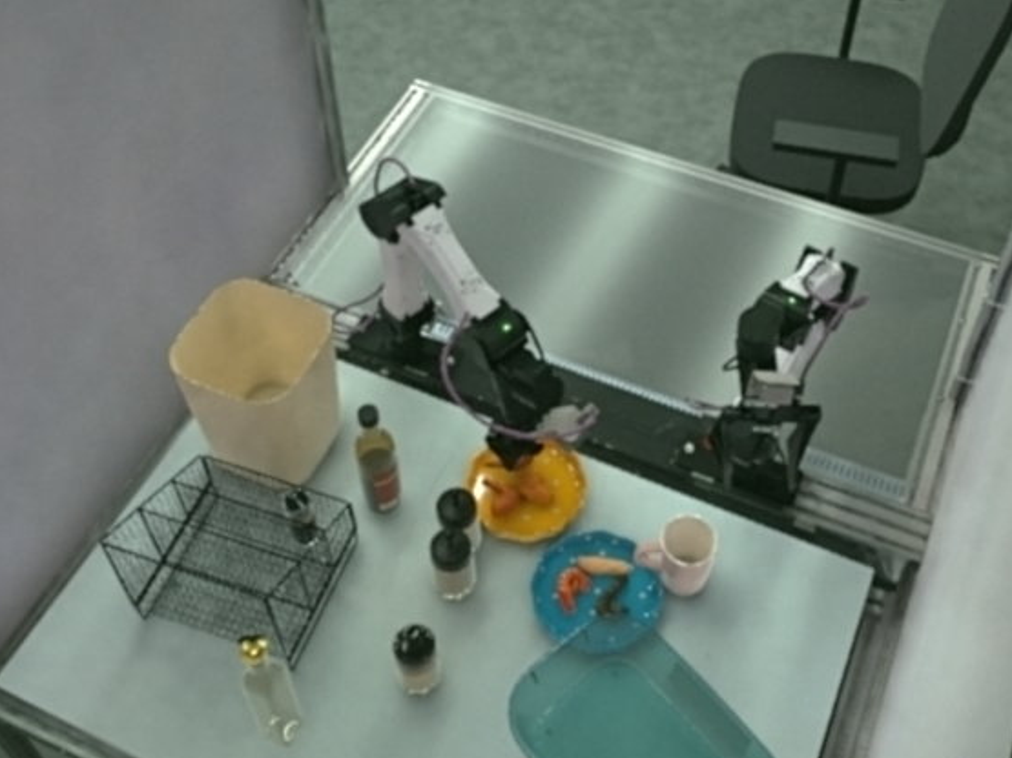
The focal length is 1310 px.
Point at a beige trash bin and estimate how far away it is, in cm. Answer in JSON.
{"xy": [259, 338], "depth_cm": 214.2}
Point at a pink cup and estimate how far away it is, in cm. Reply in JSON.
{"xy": [682, 553], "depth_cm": 201.4}
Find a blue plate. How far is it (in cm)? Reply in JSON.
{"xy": [555, 562], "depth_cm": 200.6}
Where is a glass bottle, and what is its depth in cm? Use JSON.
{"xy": [274, 720], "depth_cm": 174.6}
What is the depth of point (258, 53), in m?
2.140
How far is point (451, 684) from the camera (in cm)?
188.5
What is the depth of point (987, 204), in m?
3.612
